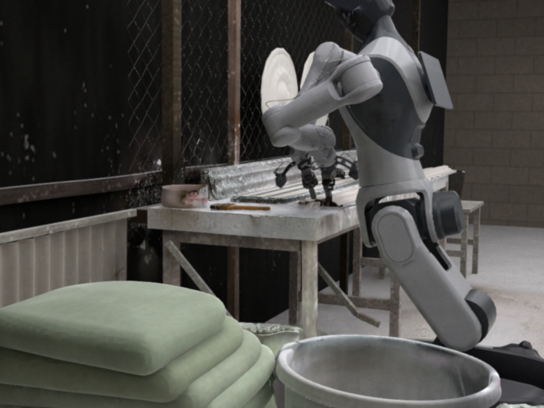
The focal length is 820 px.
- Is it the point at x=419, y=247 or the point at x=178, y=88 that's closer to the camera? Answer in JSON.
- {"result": "point at x=419, y=247"}
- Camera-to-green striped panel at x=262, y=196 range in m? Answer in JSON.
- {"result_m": 3.21}
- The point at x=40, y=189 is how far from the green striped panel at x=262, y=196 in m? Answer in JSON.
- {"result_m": 0.88}
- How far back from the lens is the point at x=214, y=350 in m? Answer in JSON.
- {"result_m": 1.74}
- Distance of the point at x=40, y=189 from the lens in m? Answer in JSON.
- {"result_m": 2.75}
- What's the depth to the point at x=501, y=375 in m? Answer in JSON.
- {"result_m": 2.79}
